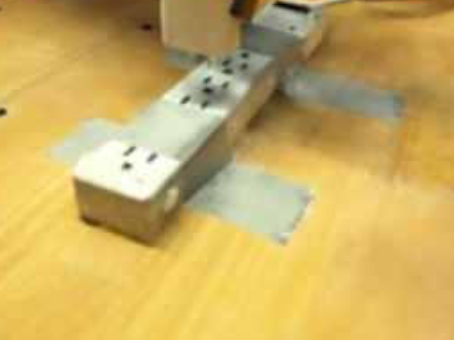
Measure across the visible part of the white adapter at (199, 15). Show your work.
Actual size ≈ 4.0 cm
Edge pixels: (160, 15), (230, 15)
Apparent size = 230 - 160 = 70 px
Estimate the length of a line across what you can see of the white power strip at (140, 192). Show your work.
Actual size ≈ 5.3 cm
Edge pixels: (73, 170), (180, 205)
Apparent size = √((180 - 73)² + (205 - 170)²) = 113 px
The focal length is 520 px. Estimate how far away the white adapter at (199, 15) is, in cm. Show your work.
Depth = focal length · actual size / apparent size = 520 · 4.0 / 70 = 29.7 cm
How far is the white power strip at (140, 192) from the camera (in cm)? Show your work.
Depth = focal length · actual size / apparent size = 520 · 5.3 / 113 = 24.4 cm
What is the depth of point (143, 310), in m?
0.215
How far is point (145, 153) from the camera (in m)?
0.260
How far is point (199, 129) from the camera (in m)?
0.281
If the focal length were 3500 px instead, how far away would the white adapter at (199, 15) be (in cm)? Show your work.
Depth = focal length · actual size / apparent size = 3500 · 4.0 / 70 = 200.0 cm
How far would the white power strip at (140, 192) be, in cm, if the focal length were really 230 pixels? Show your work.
Depth = focal length · actual size / apparent size = 230 · 5.3 / 113 = 10.8 cm
